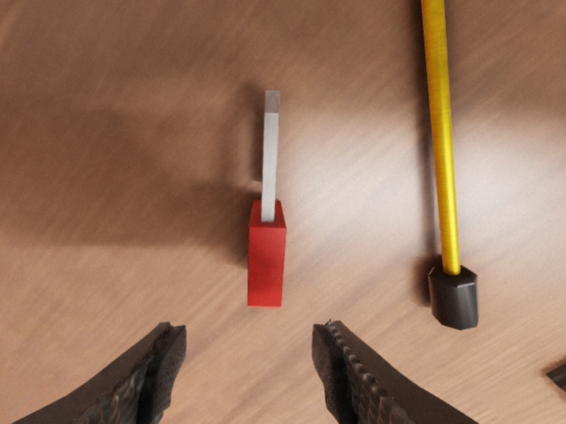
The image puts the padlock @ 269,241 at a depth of 0.11 m.
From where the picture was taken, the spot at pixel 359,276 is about 0.17 m away.
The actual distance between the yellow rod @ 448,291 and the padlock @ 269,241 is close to 0.11 m.
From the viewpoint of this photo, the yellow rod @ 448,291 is 0.15 m away.
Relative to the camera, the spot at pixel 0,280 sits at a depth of 0.15 m.
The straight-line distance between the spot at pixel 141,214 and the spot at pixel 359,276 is 0.14 m.
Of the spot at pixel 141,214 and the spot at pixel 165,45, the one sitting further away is the spot at pixel 141,214.
